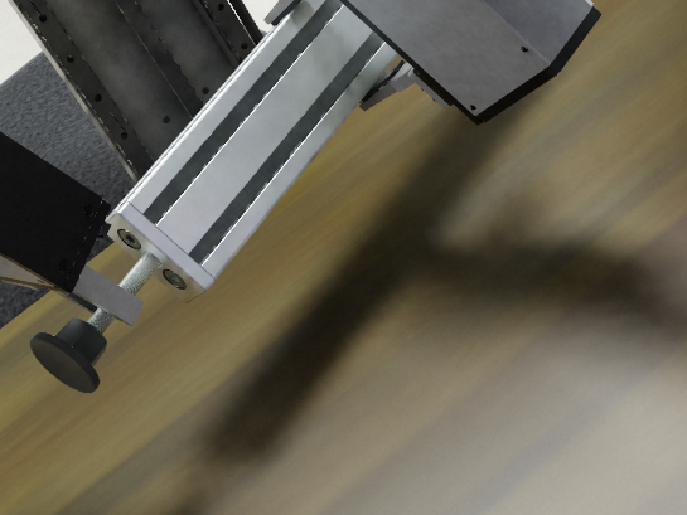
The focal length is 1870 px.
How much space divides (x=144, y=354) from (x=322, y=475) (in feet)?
0.635

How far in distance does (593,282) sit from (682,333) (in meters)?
0.073

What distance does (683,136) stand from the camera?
40.81 inches

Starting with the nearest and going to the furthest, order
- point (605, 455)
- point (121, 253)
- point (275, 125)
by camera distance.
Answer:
1. point (605, 455)
2. point (275, 125)
3. point (121, 253)

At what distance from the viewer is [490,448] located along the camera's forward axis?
3.041ft

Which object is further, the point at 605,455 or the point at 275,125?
the point at 275,125

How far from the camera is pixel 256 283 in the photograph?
1.122 m

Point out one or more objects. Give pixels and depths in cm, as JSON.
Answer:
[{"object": "silver aluminium post", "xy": [214, 214], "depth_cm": 94.6}]

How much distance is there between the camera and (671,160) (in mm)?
1026

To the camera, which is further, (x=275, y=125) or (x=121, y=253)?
(x=121, y=253)

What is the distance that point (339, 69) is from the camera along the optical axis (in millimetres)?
997

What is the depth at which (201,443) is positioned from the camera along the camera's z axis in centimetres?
103.5

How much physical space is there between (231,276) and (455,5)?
0.318 metres

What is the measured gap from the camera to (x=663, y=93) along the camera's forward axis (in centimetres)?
107.4

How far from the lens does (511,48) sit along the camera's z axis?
0.875 meters

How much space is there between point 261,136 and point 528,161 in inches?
7.52

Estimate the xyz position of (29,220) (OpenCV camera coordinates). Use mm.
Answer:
(-131, -15, 791)

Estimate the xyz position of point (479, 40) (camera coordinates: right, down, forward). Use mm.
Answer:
(65, -103, 885)
